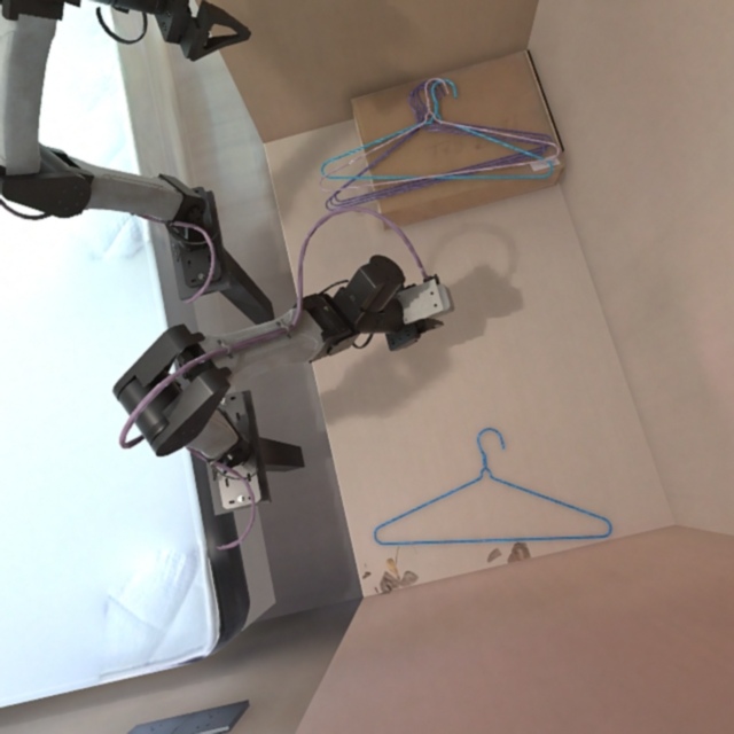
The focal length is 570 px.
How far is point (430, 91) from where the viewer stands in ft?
3.554

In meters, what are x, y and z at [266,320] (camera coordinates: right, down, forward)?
(-0.281, -0.130, 1.584)

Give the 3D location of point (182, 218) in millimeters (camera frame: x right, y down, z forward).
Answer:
(-318, -257, 977)

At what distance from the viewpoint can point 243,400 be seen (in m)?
1.024

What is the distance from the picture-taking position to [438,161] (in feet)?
3.497

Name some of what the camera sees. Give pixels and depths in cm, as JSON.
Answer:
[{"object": "brown cardboard box", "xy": [516, 79], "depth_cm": 108.2}]

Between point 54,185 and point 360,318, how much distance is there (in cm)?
43.0

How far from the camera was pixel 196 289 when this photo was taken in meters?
1.107

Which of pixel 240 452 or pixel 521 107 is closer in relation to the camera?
pixel 240 452

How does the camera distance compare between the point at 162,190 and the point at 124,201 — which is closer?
the point at 124,201

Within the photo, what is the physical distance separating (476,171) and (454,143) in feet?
0.249

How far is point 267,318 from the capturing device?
156.8cm

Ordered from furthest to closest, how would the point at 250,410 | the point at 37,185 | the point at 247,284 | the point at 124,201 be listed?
the point at 247,284, the point at 250,410, the point at 124,201, the point at 37,185

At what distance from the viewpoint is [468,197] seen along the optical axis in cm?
107.7

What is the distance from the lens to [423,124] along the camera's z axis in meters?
1.068

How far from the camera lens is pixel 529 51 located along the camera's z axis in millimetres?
1094

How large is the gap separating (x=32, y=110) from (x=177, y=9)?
0.202m

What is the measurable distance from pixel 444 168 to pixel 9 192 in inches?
27.97
